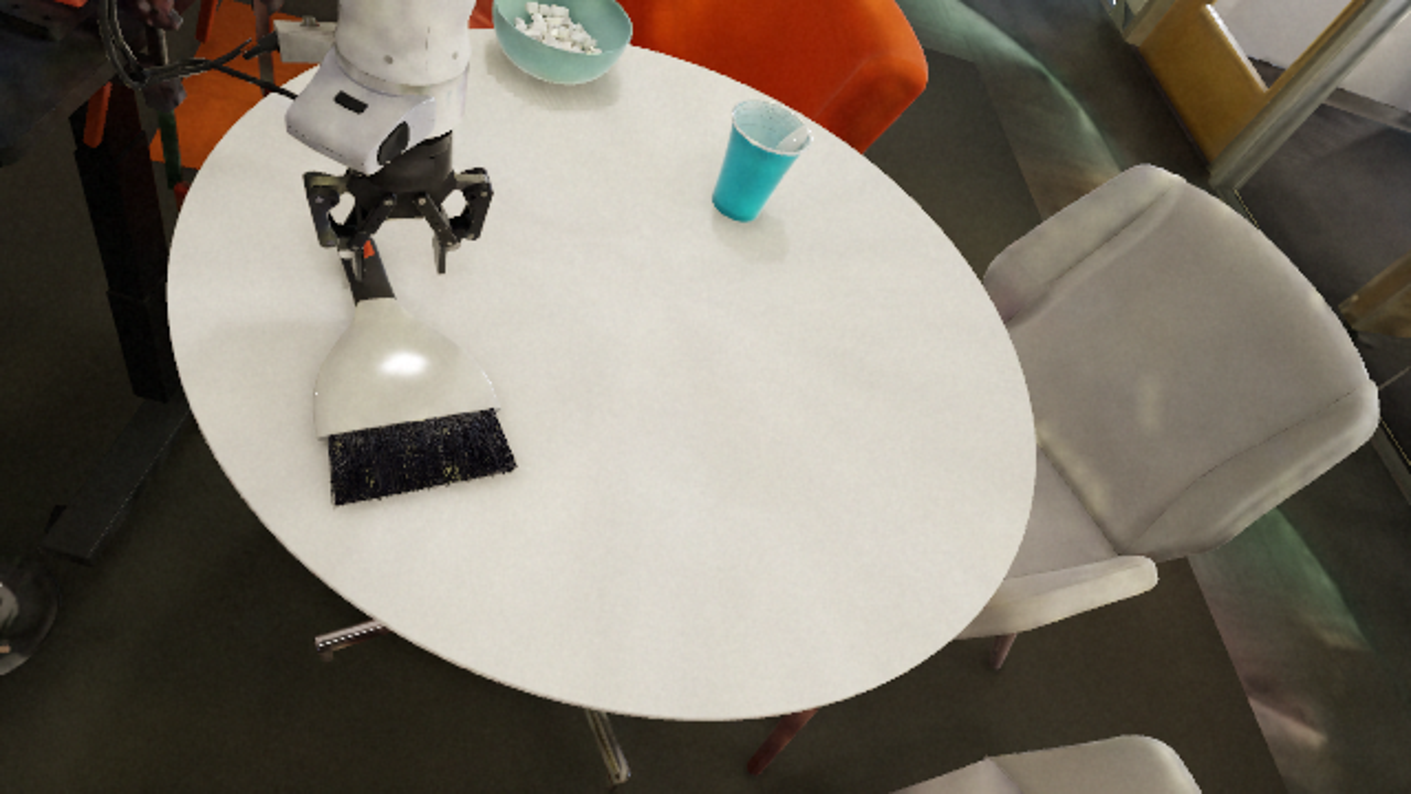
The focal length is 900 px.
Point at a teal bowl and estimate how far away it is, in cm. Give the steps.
Location: (614, 43)
Opposite edges: (498, 41), (629, 41)
Span in the image = 629 - 498 = 131 px
Actual span ≈ 16.6 cm
Distance from the camera = focal length · actual span / span in the image = 900 · 16.6 / 131 = 114.0 cm
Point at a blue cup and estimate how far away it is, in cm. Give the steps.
Location: (757, 179)
Opposite edges: (714, 202), (786, 108)
Span in the image = √((786 - 714)² + (202 - 108)²) = 118 px
Actual span ≈ 13.5 cm
Distance from the camera = focal length · actual span / span in the image = 900 · 13.5 / 118 = 103.0 cm
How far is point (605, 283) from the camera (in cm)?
94.0
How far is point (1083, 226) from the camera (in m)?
1.444
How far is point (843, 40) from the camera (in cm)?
154.0
